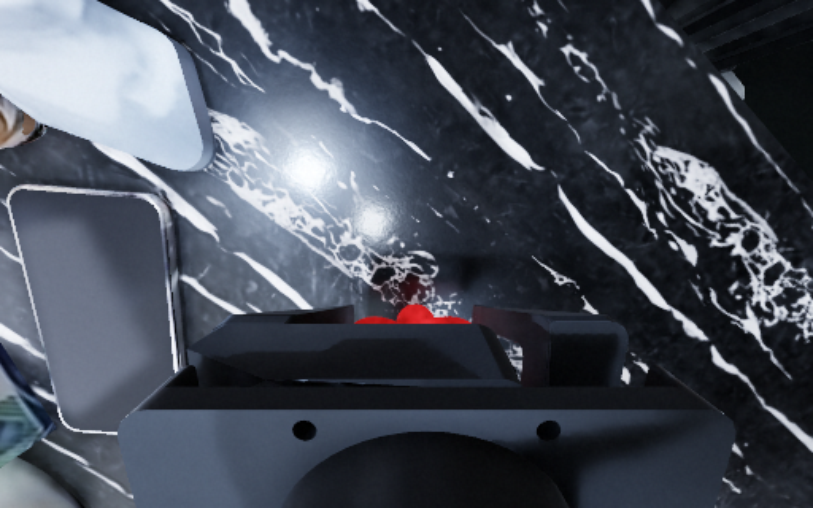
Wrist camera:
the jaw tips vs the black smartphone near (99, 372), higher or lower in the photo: Higher.
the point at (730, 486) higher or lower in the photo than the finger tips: Lower.
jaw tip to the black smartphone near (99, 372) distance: 18.0 centimeters.
